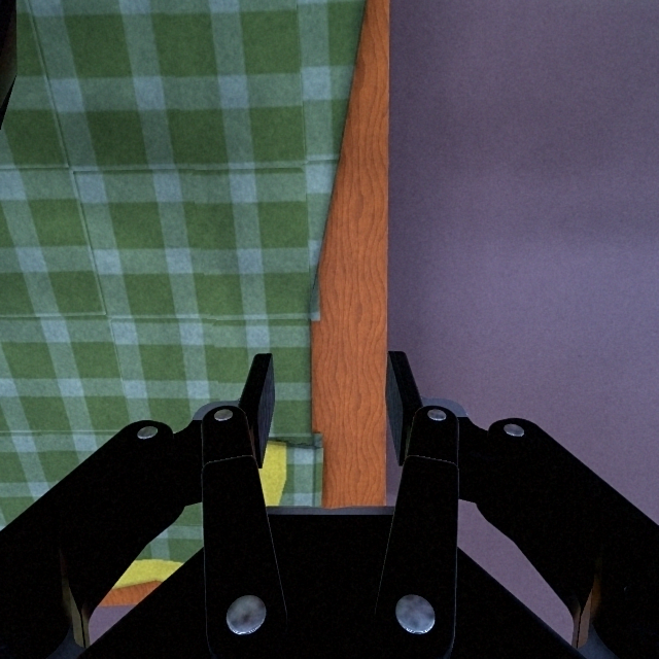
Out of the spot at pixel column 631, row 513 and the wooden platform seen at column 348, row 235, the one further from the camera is the wooden platform seen at column 348, row 235.
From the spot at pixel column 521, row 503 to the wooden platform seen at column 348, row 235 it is 6.9 in.
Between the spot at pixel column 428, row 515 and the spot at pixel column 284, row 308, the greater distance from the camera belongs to the spot at pixel column 284, row 308.
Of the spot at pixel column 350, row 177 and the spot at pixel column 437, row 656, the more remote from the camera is the spot at pixel column 350, row 177.
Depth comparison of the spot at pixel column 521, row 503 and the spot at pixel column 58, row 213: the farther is the spot at pixel column 58, row 213.
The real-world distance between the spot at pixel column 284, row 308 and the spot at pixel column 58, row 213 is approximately 5.3 in.
